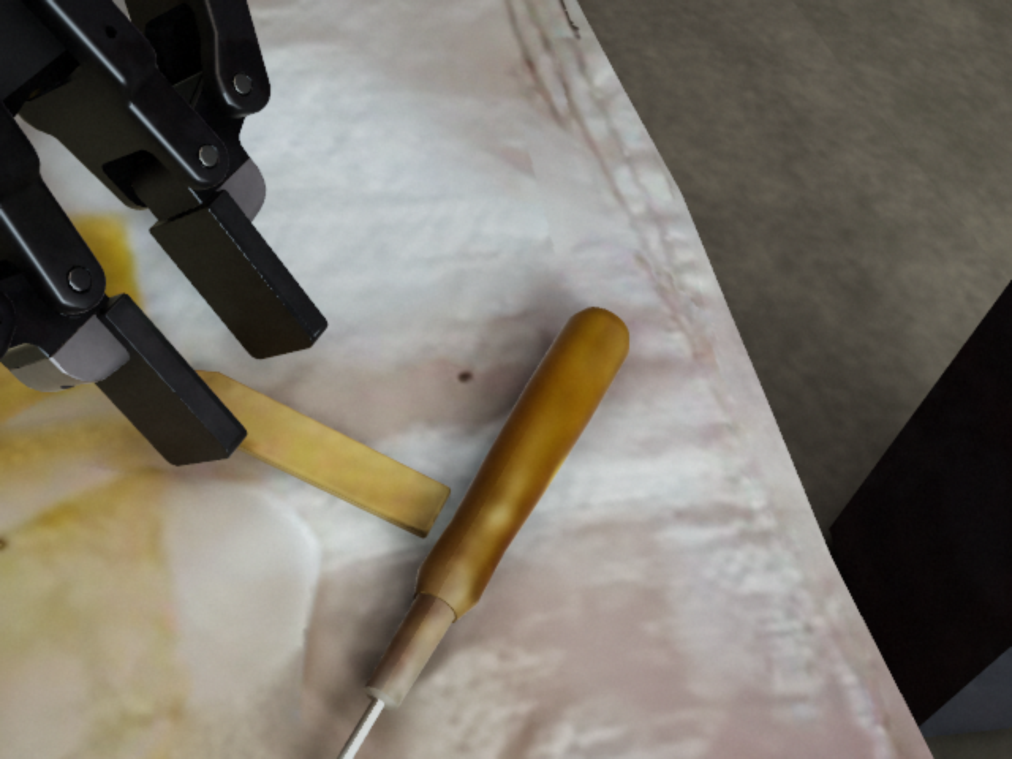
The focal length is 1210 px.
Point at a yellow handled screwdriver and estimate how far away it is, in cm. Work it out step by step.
Location: (467, 565)
Edge pixels: (450, 521), (504, 552)
Size in the image = √((504 - 450)² + (552 - 521)²) = 62 px
True size ≈ 1.3 cm
Depth = focal length × true size / size in the image = 1210 × 1.3 / 62 = 25.4 cm
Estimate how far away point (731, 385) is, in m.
0.299
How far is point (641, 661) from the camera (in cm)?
25.0
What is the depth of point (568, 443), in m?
0.266
